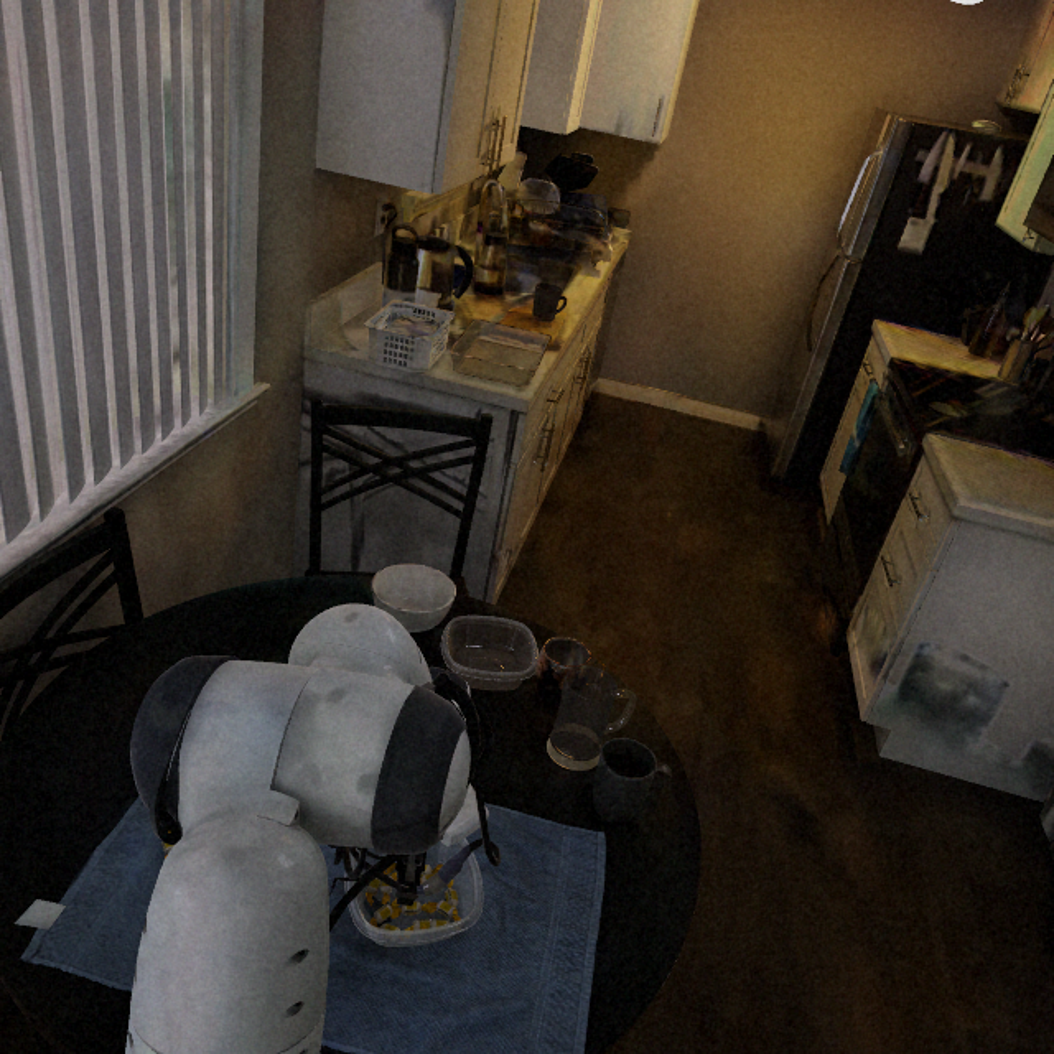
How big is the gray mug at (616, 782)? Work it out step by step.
Real size ≈ 12.1 cm
Edges: (594, 805), (650, 749)
Size in pixels = √((650 - 594)² + (805 - 749)²) = 79 px
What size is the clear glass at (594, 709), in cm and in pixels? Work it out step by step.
Real size ≈ 16.9 cm
Edges: (578, 770), (606, 670)
Size in pixels = √((606 - 578)² + (770 - 670)²) = 104 px
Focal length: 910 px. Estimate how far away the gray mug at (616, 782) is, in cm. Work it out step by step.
Distance = focal length × real size / size in pixels = 910 × 12.1 / 79 = 139.4 cm
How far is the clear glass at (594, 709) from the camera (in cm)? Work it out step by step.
Distance = focal length × real size / size in pixels = 910 × 16.9 / 104 = 147.9 cm
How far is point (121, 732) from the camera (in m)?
1.40
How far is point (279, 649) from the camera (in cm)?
163.3
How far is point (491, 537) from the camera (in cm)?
268.2
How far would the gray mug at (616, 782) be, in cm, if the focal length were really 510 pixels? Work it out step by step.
Distance = focal length × real size / size in pixels = 510 × 12.1 / 79 = 78.1 cm
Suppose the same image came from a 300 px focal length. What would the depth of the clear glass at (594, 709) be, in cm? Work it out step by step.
Distance = focal length × real size / size in pixels = 300 × 16.9 / 104 = 48.8 cm
